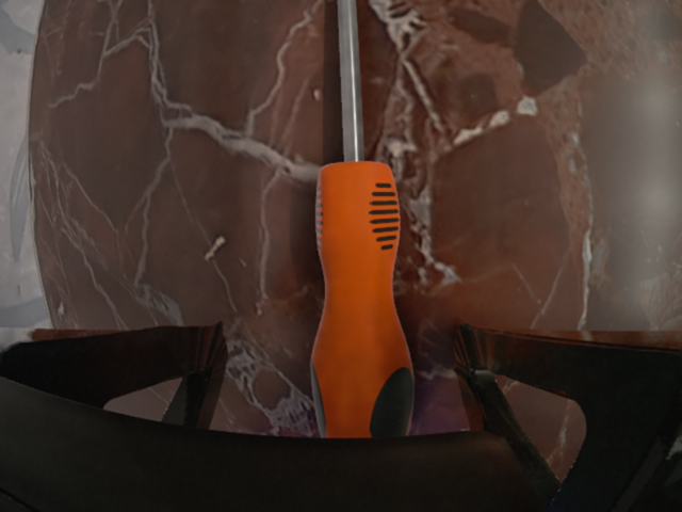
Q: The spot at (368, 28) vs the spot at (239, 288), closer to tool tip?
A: the spot at (239, 288)
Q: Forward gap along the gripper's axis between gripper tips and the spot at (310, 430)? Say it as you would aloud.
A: two centimetres
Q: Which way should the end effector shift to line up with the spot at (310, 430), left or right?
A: left
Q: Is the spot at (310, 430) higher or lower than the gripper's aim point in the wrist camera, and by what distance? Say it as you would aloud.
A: down by five centimetres
